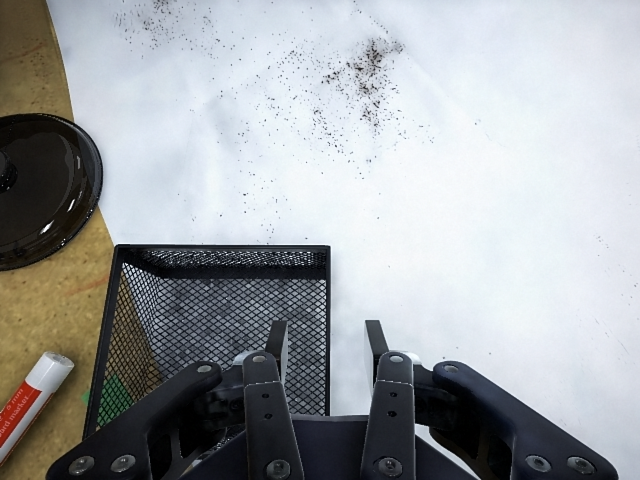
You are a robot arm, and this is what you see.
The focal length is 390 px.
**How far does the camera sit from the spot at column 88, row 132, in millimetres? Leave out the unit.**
293

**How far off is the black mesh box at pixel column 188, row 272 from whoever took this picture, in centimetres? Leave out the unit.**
25.3

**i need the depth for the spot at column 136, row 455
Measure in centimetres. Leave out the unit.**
9.6

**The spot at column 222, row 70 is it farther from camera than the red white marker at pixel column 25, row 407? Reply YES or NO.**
YES.

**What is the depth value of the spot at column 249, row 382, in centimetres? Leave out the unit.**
12.7

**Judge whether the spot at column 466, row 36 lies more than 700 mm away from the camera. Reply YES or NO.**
NO.

